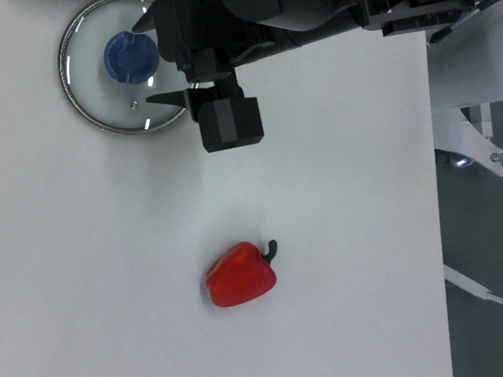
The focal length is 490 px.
The red bell pepper located at (237, 284) measures 7.8 cm across.
